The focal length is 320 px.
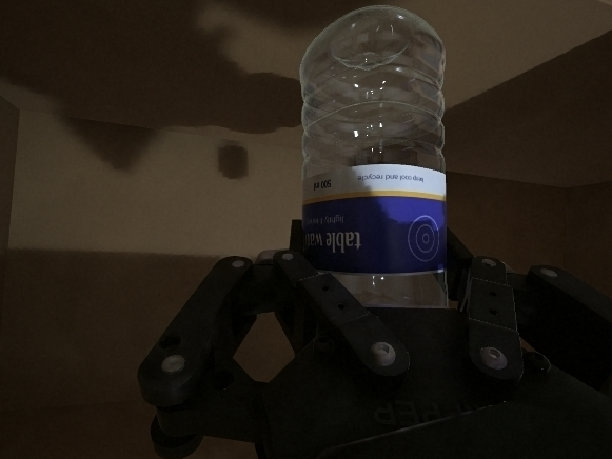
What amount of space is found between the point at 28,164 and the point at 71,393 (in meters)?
0.25

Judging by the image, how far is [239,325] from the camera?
114 mm

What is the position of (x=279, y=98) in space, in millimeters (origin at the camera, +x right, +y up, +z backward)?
(-24, 116, -285)

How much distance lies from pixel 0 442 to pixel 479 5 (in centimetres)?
47.9

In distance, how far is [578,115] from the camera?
0.29 metres

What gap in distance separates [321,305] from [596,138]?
1.359ft

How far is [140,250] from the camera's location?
365mm

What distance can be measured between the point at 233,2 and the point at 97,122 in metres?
0.27

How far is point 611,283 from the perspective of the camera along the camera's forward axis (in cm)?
50.9

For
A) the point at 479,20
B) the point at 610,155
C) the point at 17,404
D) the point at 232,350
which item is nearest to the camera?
the point at 232,350

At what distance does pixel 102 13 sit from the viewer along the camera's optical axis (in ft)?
0.61

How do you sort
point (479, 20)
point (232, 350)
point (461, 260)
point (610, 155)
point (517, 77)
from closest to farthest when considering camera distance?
point (232, 350) < point (461, 260) < point (479, 20) < point (517, 77) < point (610, 155)

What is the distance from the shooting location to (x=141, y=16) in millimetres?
188

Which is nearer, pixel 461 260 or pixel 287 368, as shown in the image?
pixel 287 368

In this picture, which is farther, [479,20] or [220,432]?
[479,20]

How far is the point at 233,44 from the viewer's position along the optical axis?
0.694 feet

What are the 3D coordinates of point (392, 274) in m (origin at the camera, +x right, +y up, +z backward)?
(0.032, -0.017, -0.120)

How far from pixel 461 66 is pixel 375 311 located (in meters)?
0.21

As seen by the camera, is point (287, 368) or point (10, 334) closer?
point (287, 368)

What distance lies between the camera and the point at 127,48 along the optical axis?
0.22 metres

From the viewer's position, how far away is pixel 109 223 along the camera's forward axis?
0.36 metres

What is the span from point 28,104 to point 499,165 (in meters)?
0.58

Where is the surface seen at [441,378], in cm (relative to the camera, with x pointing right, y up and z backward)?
(3.2, -3.5, -7.5)
